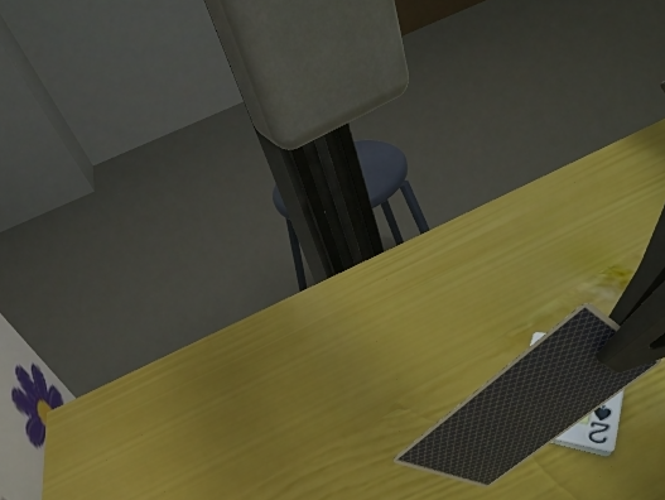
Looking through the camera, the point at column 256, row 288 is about 6.0 ft away.
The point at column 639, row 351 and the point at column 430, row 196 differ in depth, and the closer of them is the point at column 639, row 351.
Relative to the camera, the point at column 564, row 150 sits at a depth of 6.5 ft.
